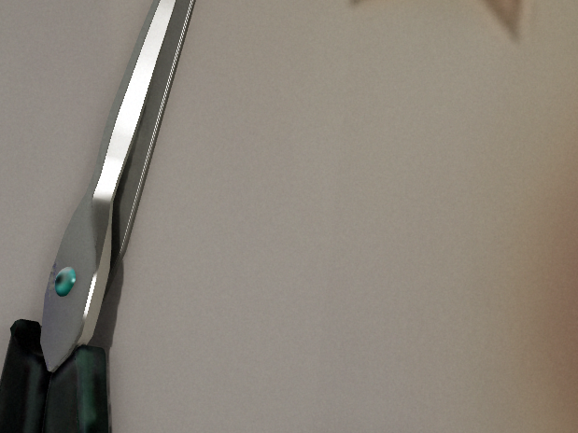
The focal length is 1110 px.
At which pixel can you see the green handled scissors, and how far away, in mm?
(58, 412), 298 mm

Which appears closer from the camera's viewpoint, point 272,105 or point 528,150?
point 528,150

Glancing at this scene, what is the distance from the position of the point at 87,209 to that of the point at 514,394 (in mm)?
132

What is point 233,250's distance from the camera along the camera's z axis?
0.294 m

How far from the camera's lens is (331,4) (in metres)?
0.294

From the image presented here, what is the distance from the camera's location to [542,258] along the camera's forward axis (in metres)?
0.248

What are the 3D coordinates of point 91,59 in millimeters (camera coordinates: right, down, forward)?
(-58, -47, 333)

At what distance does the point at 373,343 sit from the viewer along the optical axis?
26.7 centimetres

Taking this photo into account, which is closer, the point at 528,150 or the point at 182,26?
the point at 528,150

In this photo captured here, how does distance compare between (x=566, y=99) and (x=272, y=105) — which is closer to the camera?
(x=566, y=99)

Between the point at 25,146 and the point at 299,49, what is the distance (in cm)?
9.6

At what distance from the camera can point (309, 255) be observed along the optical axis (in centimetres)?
28.2

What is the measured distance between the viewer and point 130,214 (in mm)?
311

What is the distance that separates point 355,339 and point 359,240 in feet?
0.080

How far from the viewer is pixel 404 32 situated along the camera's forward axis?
0.916ft

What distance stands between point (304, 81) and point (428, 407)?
0.092 m

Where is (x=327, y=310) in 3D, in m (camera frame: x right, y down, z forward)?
(0.010, 0.023, 0.276)

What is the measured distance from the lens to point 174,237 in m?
0.304
